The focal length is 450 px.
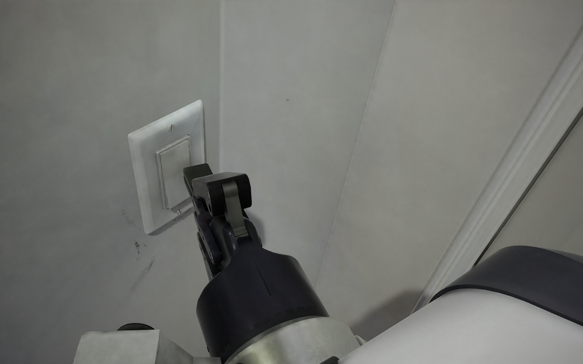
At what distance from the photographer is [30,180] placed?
11.28 inches

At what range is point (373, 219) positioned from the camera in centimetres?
31.5

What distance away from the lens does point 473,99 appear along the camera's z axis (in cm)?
22.2

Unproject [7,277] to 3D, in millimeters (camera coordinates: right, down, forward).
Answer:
(-199, 67, 315)

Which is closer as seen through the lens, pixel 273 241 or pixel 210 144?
pixel 210 144

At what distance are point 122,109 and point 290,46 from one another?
0.405 feet

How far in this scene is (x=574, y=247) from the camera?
1.167ft

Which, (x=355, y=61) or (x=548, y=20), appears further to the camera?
(x=355, y=61)

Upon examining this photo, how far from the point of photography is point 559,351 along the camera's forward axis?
105 mm

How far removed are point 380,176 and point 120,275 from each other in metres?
0.266

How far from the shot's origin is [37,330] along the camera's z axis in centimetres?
37.0

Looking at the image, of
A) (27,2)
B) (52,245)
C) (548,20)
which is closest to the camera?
(548,20)

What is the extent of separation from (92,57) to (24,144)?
66mm

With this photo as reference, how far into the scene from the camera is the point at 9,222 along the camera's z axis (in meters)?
0.292

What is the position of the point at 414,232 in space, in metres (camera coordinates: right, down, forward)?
(0.080, 0.033, 0.294)

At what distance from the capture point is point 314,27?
0.284 meters

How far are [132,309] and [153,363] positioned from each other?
29.1 cm
